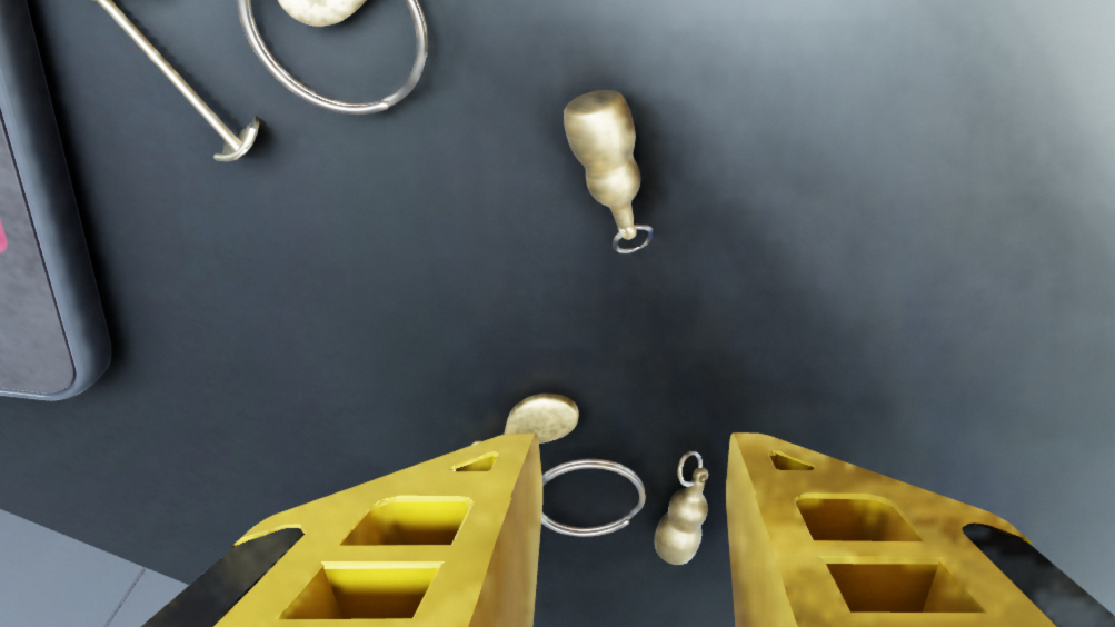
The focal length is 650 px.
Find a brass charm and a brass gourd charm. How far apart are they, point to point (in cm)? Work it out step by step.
Brass charm: at (558, 418), depth ≈ 14.3 cm
Brass gourd charm: at (608, 160), depth ≈ 10.6 cm
Difference in the image plane ≈ 5.1 cm
Depth difference = 14.3 − 10.6 = 3.7 cm
Straight-line distance = √(difference in the image plane² + depth difference²) = √(5.1² + 3.7²) = 6.3 cm
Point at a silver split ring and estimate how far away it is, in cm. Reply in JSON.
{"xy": [547, 523], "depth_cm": 16.2}
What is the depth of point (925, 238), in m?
0.13
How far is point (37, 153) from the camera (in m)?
0.10
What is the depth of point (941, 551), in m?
0.06
